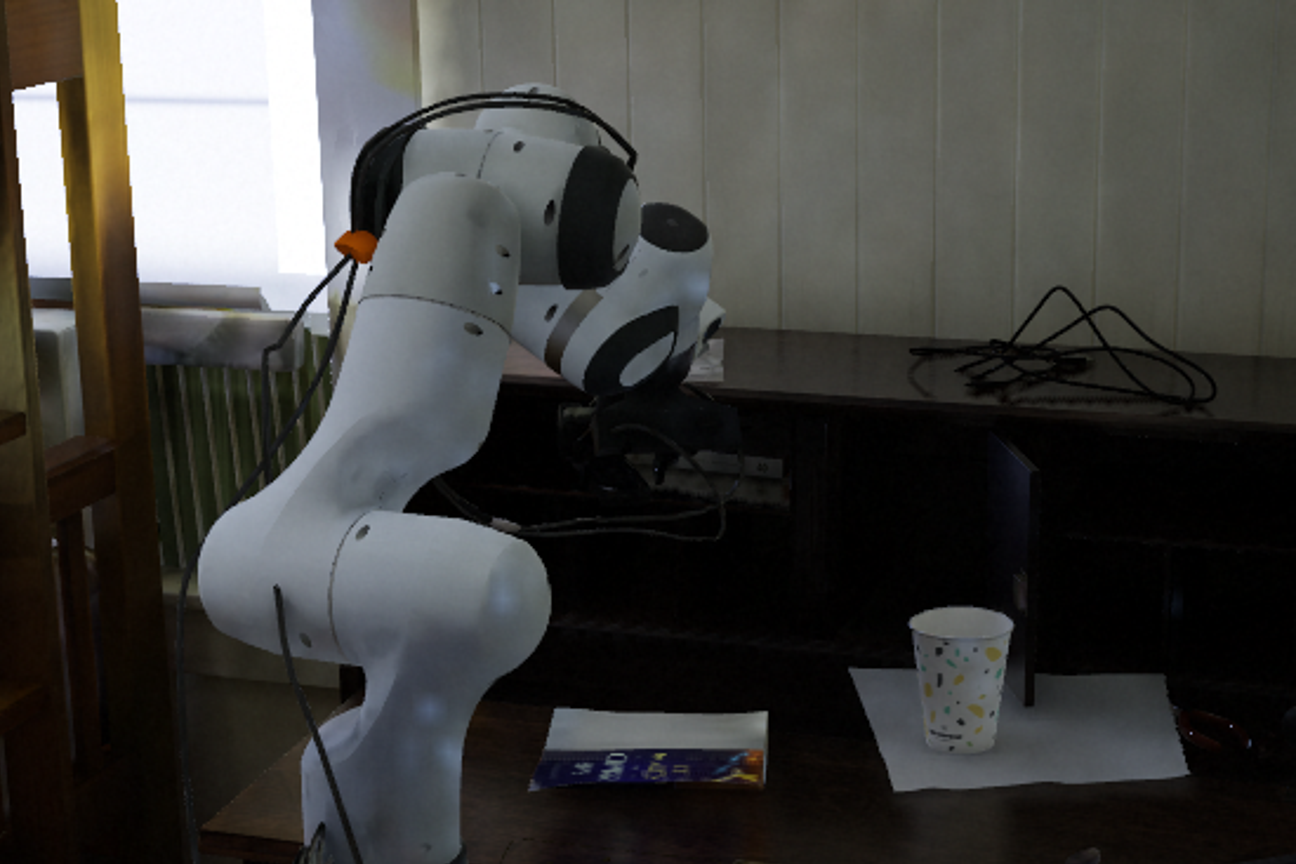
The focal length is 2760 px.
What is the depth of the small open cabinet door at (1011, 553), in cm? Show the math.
True size ≈ 22.9 cm
Edge pixels: (1009, 687), (1014, 445)
Apparent size = √((1014 - 1009)² + (687 - 445)²) = 242 px
Depth = focal length × true size / apparent size = 2760 × 22.9 / 242 = 261.2 cm
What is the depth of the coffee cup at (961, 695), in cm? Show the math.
True size ≈ 13.2 cm
Edge pixels: (961, 607), (961, 752)
Apparent size = 752 - 607 = 145 px
Depth = focal length × true size / apparent size = 2760 × 13.2 / 145 = 251.3 cm
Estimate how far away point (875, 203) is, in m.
2.863
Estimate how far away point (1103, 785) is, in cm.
235.4
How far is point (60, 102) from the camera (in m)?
3.007
